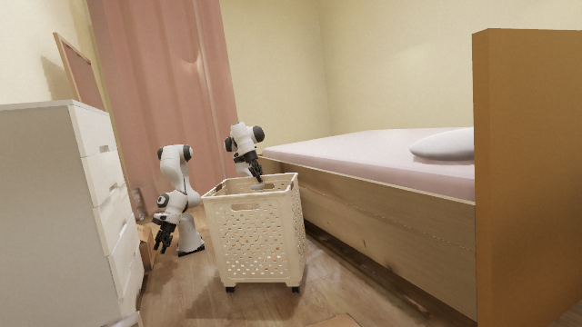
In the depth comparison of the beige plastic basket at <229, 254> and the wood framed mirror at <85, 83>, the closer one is the beige plastic basket.
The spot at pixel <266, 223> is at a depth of 1173 millimeters.
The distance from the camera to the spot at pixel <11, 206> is 867 millimeters.
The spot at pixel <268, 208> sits 1152 millimeters from the camera.
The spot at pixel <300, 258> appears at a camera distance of 1244 millimeters.
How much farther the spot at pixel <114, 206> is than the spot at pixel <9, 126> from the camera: 331 millimeters.
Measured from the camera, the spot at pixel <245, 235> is 1206 millimeters away.
